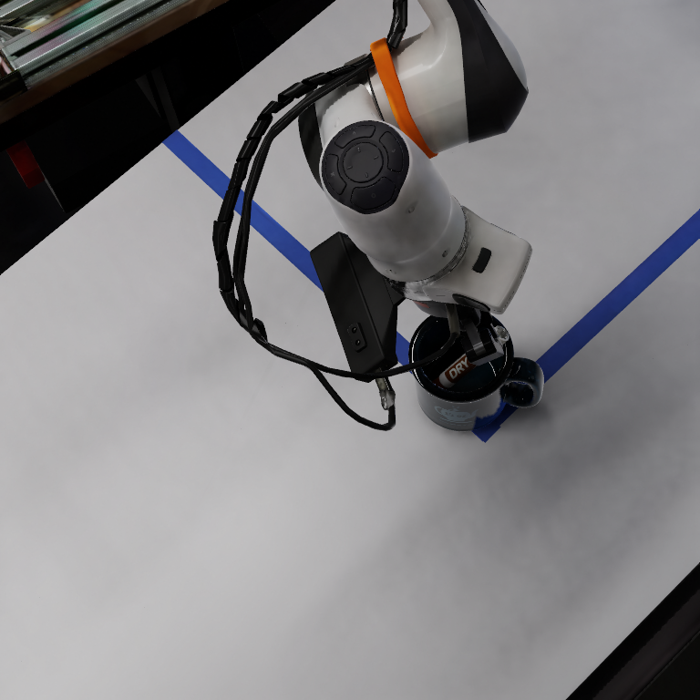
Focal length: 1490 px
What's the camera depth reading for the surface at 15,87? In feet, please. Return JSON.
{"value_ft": 5.5}
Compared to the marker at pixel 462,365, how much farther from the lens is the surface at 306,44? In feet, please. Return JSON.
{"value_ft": 0.9}
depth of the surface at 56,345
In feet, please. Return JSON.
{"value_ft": 5.3}
